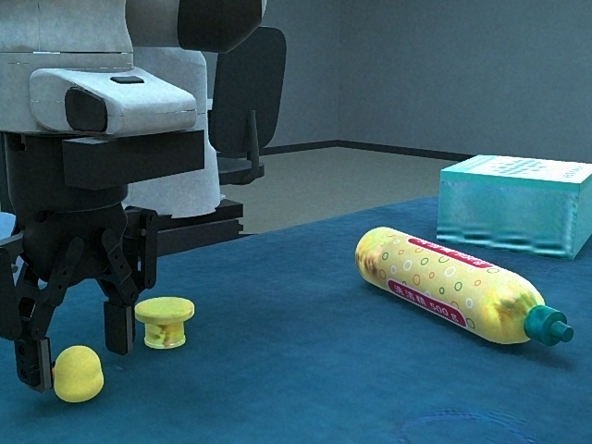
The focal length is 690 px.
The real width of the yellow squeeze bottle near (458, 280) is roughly six centimetres.
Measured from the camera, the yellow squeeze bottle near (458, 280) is fifty-eight centimetres away.
